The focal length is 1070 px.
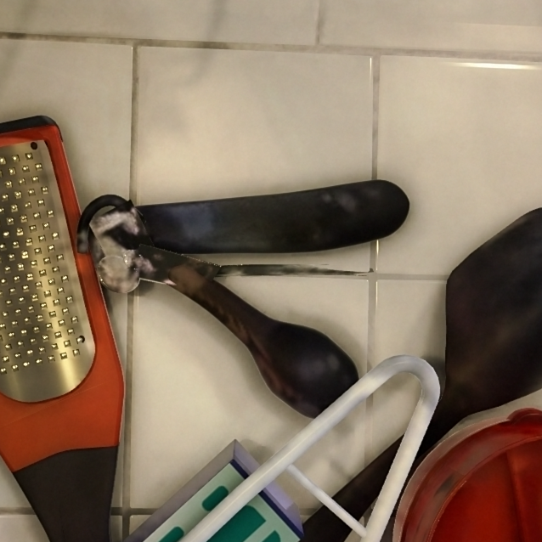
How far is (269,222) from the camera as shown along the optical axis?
48.2cm

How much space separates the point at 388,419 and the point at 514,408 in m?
0.060

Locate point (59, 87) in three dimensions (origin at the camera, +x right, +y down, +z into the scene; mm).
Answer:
(-96, -84, 489)

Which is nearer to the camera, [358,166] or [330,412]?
[330,412]

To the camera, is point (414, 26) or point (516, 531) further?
point (414, 26)

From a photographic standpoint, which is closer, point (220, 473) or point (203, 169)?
point (220, 473)

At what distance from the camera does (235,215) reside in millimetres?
482

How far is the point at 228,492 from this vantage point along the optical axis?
1.391 ft

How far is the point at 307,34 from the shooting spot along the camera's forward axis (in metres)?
0.497

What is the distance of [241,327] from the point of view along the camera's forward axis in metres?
0.475

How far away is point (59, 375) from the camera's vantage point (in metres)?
0.472

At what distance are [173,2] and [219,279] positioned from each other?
0.422 ft

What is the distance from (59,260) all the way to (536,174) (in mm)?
225

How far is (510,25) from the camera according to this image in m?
0.504

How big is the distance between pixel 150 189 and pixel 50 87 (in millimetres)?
65

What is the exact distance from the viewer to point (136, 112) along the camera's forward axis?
49.2cm

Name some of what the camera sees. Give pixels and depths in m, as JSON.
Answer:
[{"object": "black utensil", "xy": [268, 228], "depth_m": 0.482}, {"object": "red grater", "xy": [71, 412], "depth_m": 0.476}]

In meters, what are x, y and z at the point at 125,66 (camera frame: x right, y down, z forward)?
(-0.067, -0.094, 0.491)
